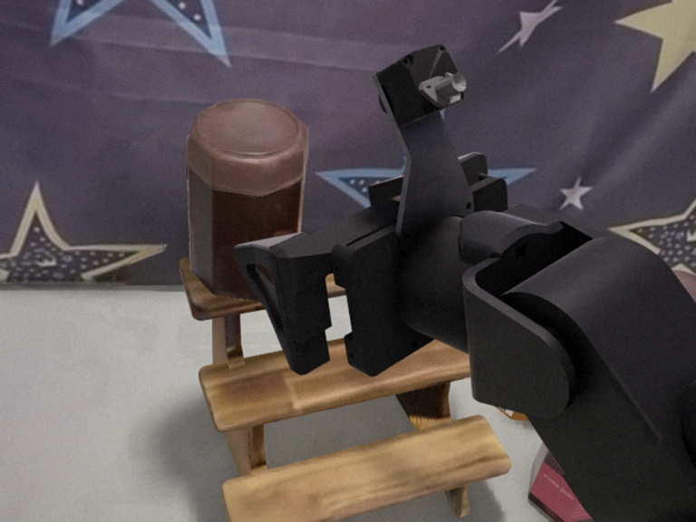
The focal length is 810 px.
<question>What's the range from the camera to the spot at (306, 119)?
A) 24.6 inches
B) 53.4 inches</question>
<answer>A</answer>
<question>In this picture, how far from the camera is the spot at (204, 32)?
A) 22.2 inches
B) 35.4 inches</question>
<answer>A</answer>
<question>Which is the more distant of the spot at (410, 69) and the spot at (502, 43)?
A) the spot at (502, 43)
B) the spot at (410, 69)</question>
<answer>A</answer>
<question>Can you tell how far the spot at (227, 109) is from the camera?
A) 18.9 inches
B) 11.6 inches
C) 30.8 inches</question>
<answer>A</answer>
